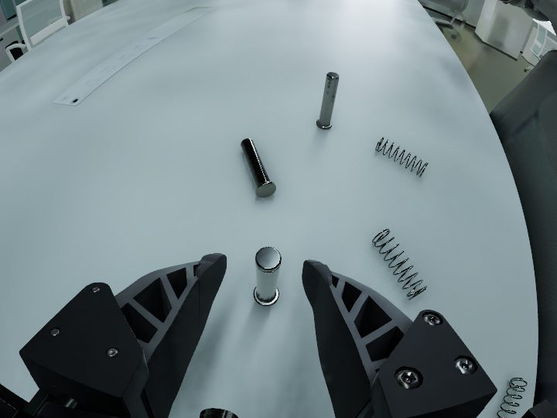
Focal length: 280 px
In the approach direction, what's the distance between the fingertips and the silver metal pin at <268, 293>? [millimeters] Around 20 millimeters
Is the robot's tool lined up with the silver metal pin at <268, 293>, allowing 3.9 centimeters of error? Yes
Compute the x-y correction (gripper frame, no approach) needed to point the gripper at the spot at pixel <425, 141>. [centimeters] 16.6 centimeters to the right, 6.1 centimeters up
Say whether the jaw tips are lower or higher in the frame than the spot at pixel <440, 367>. Higher
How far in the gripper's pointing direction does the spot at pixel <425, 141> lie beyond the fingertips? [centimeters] Around 16.8 centimeters
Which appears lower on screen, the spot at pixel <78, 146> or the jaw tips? The jaw tips
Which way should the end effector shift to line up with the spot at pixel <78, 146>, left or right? Left
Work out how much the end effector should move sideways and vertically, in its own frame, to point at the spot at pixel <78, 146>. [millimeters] 213 millimeters to the left, 56 millimeters up
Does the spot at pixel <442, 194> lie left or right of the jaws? Right
